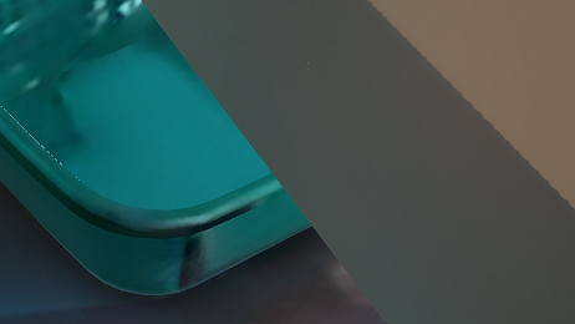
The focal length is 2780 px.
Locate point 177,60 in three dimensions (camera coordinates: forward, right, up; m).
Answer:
(1.539, -0.061, 0.056)

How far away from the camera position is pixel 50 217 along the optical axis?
4.649 ft

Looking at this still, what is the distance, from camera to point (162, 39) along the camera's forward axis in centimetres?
155.0

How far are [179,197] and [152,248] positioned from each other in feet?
0.305

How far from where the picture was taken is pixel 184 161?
4.870 feet

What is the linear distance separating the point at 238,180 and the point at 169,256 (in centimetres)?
10.7

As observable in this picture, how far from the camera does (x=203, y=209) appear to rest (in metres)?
1.352

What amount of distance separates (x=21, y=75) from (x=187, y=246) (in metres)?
0.177

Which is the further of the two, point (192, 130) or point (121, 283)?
point (192, 130)

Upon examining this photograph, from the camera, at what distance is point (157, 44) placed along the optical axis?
1547 millimetres

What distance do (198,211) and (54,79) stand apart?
19.8cm

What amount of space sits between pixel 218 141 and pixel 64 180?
159mm

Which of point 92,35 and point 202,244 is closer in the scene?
point 202,244

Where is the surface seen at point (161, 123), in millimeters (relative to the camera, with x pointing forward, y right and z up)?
(1503, -68, 21)

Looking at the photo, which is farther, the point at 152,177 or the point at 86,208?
the point at 152,177

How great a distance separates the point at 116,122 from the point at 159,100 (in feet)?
0.099

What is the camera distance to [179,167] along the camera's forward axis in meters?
1.481

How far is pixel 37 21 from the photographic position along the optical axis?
4.889ft

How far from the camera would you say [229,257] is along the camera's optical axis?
4.654 feet

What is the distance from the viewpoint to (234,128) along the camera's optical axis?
150.5cm

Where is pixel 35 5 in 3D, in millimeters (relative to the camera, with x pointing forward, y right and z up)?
(1483, -135, 84)
